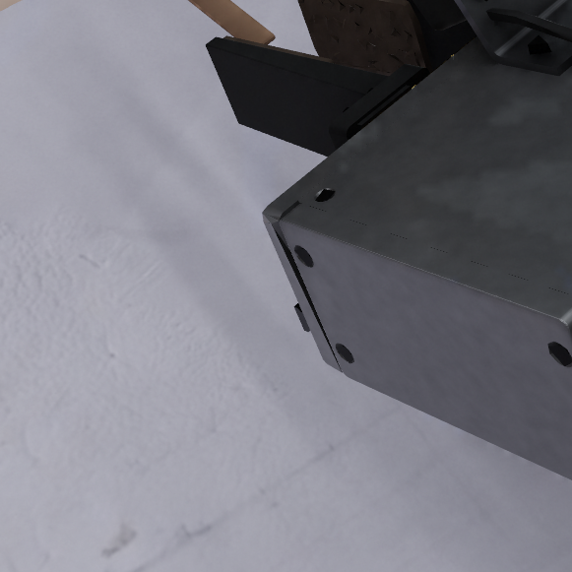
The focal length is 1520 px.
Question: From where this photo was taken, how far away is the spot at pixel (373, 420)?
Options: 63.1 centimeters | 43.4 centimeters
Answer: 43.4 centimeters

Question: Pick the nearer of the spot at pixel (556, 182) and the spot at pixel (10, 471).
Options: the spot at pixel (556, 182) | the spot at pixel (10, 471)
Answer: the spot at pixel (556, 182)

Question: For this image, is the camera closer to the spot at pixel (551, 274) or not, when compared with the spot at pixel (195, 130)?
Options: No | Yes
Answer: Yes

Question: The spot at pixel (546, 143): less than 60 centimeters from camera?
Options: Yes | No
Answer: Yes

